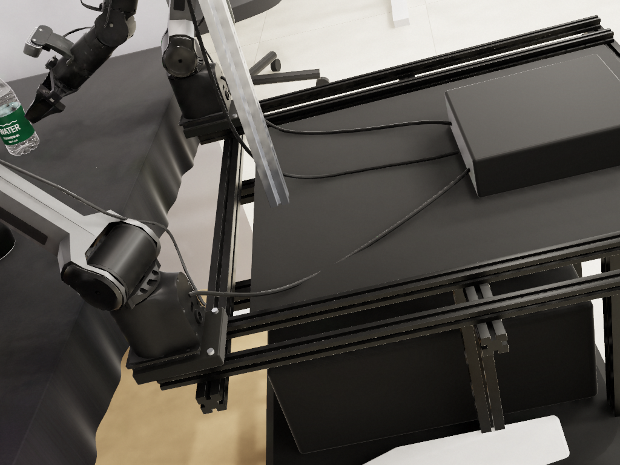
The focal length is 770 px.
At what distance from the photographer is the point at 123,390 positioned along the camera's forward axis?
1968 mm

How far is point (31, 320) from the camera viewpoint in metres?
1.005

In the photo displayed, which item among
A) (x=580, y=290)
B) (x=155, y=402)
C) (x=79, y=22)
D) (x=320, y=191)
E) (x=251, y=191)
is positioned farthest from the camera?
(x=155, y=402)

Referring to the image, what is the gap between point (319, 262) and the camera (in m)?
1.047

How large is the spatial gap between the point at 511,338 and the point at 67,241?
718mm

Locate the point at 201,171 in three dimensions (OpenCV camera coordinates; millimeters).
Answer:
(-273, -154, 1935)

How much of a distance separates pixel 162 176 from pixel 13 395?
546 millimetres

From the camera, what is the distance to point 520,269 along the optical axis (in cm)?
93.1

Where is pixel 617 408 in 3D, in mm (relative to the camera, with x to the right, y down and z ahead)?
(507, 290, 1260)

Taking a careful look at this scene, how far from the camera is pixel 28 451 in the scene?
835 mm

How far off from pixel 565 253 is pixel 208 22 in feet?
1.780

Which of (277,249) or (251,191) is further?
(251,191)

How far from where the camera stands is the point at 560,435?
125.6 centimetres

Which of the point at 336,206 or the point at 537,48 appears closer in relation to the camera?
the point at 336,206

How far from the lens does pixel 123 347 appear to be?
1.093 metres

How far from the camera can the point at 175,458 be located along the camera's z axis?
174.5cm

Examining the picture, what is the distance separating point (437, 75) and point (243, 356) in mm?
690
